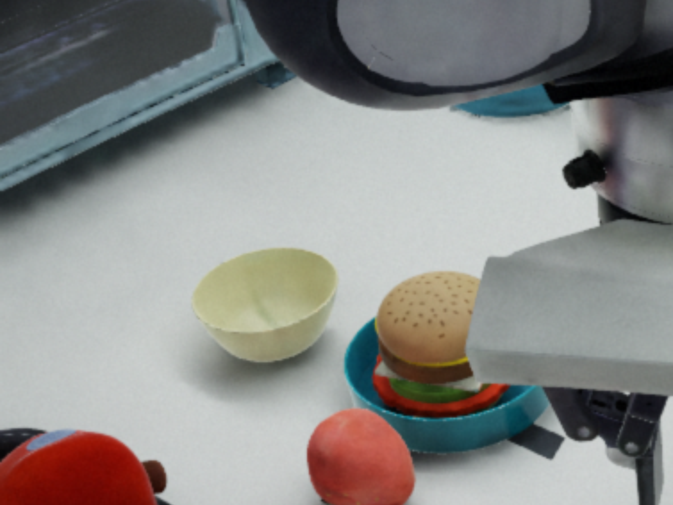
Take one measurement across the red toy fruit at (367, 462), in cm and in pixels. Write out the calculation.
Actual span ≈ 5.1 cm
Opposite edges: (307, 462), (412, 462)
Span in the image = 412 − 307 = 105 px
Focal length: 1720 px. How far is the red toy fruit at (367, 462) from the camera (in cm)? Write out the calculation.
Depth = focal length × actual span ÷ span in the image = 1720 × 5.1 ÷ 105 = 83.5 cm
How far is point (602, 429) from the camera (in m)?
0.664
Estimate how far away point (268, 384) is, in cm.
94.7
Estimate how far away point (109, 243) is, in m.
1.079
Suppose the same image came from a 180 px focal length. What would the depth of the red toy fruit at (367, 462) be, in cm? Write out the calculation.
Depth = focal length × actual span ÷ span in the image = 180 × 5.1 ÷ 105 = 8.7 cm
